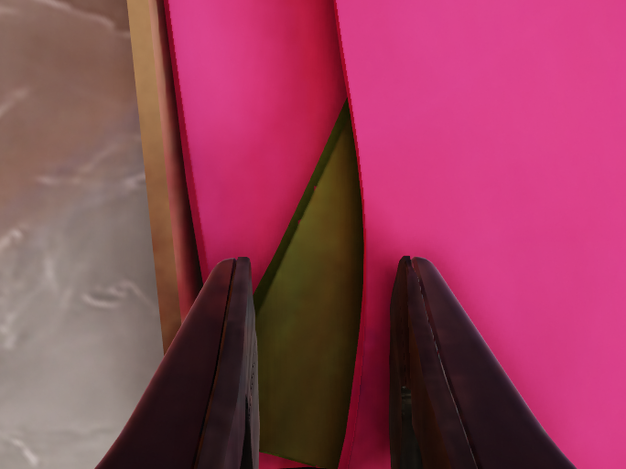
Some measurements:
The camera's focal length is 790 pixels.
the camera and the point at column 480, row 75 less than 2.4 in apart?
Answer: no
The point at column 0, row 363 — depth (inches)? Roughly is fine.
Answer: 7 in
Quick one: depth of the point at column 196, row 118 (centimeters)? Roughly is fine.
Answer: 12 cm
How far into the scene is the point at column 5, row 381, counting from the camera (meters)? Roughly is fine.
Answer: 0.17 m
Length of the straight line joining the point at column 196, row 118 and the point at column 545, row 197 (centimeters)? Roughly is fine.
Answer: 5 cm
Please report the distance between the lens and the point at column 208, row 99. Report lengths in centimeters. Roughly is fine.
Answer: 12 cm
